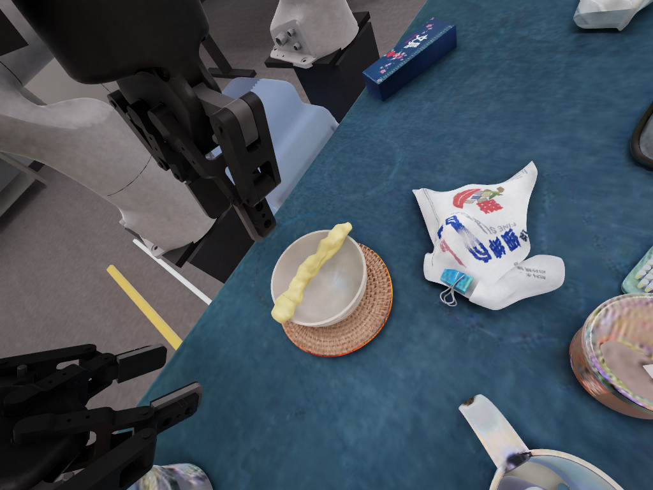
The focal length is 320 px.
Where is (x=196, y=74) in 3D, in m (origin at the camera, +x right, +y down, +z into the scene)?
(-0.064, -0.083, 0.156)

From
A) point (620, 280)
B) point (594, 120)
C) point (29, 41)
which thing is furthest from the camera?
point (594, 120)

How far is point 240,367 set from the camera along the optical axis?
1.356ft

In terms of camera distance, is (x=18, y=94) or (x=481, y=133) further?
(x=481, y=133)

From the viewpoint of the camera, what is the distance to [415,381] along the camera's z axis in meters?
0.329

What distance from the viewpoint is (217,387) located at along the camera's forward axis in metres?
0.411

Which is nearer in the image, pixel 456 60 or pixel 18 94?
pixel 18 94

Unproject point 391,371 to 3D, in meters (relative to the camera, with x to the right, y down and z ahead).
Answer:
(0.070, 0.136, 0.343)

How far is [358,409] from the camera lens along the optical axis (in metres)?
0.337

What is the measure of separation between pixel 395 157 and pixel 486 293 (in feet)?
0.838

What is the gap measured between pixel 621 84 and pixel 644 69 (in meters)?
0.032

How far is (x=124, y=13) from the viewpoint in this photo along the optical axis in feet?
0.422

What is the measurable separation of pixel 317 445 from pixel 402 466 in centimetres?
8.9

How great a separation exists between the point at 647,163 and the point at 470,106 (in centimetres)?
22.3

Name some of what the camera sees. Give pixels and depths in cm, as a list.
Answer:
- dark blue box (392, 70): 52.8 cm
- blue binder clip (455, 282): 32.6 cm
- white flour bag (495, 245): 32.2 cm
- lumpy yellow stick (326, 244): 35.4 cm

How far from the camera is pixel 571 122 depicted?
0.403m

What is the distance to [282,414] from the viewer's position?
36.4cm

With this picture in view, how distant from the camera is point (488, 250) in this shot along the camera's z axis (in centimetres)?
32.8
